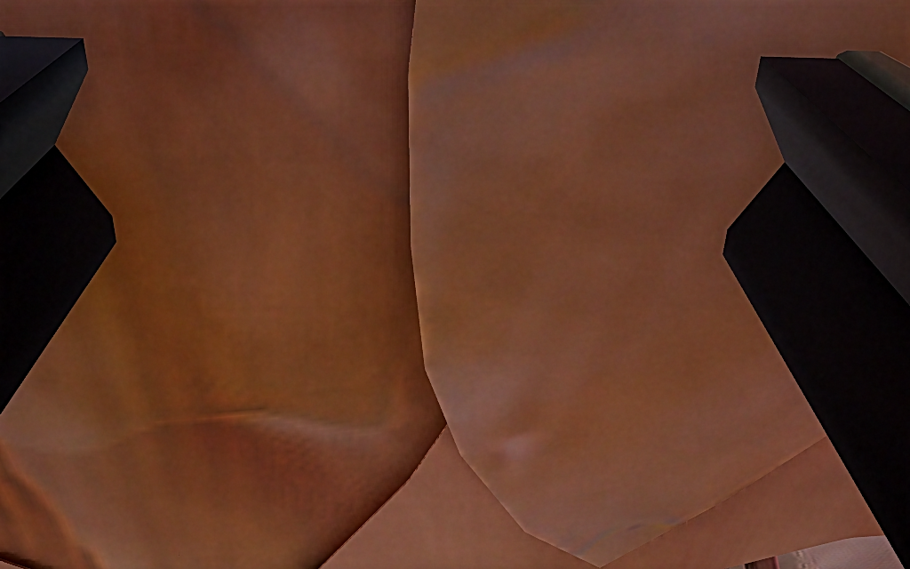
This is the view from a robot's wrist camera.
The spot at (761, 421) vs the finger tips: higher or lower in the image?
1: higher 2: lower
2
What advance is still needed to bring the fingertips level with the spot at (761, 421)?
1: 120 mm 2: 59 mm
2
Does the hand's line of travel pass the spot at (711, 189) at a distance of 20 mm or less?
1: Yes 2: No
2
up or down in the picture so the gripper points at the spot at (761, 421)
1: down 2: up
1
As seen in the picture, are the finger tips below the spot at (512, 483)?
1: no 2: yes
1
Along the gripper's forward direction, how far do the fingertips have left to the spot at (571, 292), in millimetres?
32 mm
